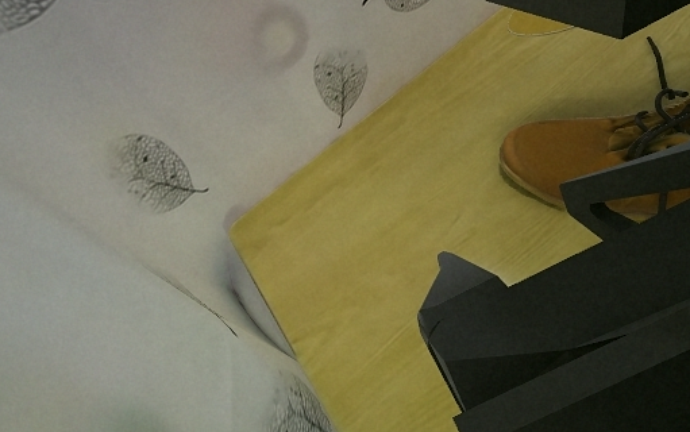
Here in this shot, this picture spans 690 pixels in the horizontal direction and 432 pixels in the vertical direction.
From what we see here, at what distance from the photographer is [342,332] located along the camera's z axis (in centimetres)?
41.1

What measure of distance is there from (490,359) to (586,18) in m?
0.054

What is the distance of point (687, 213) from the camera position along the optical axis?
0.073m

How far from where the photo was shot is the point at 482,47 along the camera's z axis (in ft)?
1.839

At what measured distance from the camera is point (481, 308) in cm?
7.5

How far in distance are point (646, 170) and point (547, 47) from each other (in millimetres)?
501

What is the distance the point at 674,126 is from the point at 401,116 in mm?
303

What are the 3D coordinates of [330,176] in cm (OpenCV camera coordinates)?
(-2.2, -5.7, 53.4)

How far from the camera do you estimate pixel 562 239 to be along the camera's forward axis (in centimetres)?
38.6

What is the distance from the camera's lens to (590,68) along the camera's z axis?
47.9 centimetres

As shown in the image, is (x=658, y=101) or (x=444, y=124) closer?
(x=658, y=101)

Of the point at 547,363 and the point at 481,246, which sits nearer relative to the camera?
the point at 547,363

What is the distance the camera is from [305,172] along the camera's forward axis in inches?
21.81

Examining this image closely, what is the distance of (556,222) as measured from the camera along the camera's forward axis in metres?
0.396

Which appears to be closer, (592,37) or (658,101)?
(658,101)

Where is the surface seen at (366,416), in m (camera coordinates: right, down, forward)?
(0.020, 0.193, 0.362)

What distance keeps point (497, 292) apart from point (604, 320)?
0.018 m

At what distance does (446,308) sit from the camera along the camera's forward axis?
0.260 ft

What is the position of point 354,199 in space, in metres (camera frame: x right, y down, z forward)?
(0.012, -0.023, 0.499)

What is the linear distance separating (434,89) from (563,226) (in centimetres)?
26.8

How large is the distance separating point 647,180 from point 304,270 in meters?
0.392

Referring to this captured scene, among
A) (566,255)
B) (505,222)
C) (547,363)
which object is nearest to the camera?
(547,363)

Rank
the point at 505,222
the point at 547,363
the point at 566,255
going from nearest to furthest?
the point at 547,363
the point at 566,255
the point at 505,222
